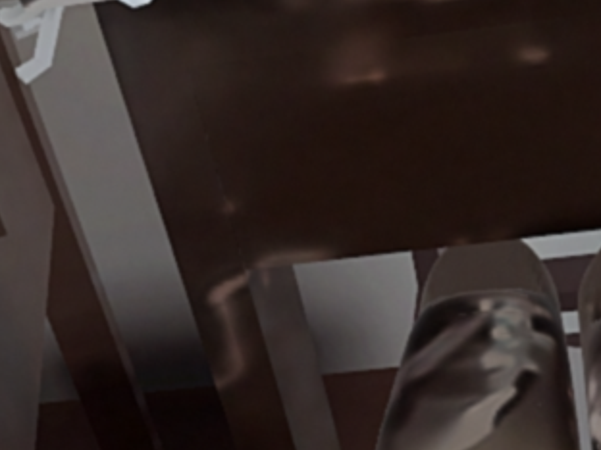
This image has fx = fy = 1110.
Estimate the depth separation of the beige shoe at (470, 445) relative to the spot at pixel (524, 220).
approximately 8.6 in
how far away is the spot at pixel (569, 27) from the camera in this shot
approximately 10.6 in
What's the camera depth reading for the spot at pixel (586, 222)?
approximately 11.5 in
The spot at pixel (363, 106) is how far from the camera?
approximately 11.3 in
How far from the camera would you say the spot at pixel (255, 395) is?
approximately 13.2 in
please estimate depth for the spot at pixel (503, 233)
approximately 11.7 in
Work out how far the spot at pixel (303, 239) is from the camera's viewpoint.
approximately 12.1 in
Determine the distance from the spot at pixel (255, 395) to the beige shoe at (470, 445).
approximately 8.2 in
